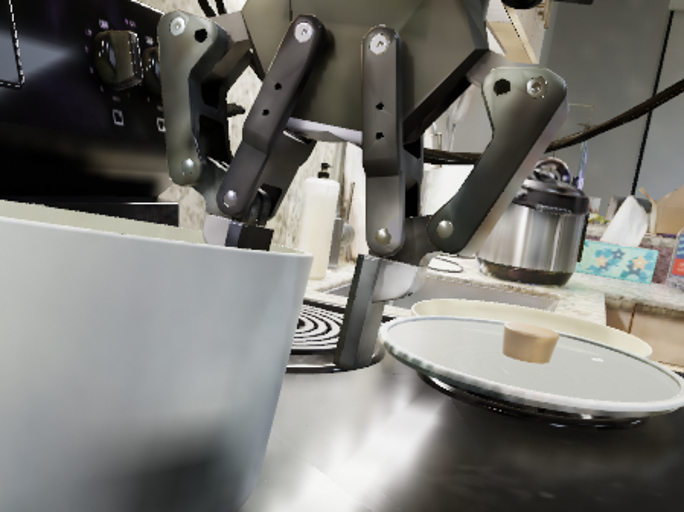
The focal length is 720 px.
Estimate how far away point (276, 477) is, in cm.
35.2
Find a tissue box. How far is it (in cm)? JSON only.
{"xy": [605, 255], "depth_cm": 205.7}
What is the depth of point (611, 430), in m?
0.50
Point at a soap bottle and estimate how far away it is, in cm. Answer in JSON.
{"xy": [319, 189], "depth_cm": 127.9}
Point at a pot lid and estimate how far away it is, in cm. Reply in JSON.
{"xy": [585, 368], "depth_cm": 57.6}
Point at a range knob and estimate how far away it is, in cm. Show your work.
Pixel: (110, 44)
Endpoints: (94, 63), (139, 56)
Span in the image = √((139 − 94)² + (63 − 56)²) = 46 px
Real span ≈ 4.0 cm
Depth = focal length × real span / span in the image = 720 × 4.0 / 46 = 62.6 cm
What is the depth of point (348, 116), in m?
0.23
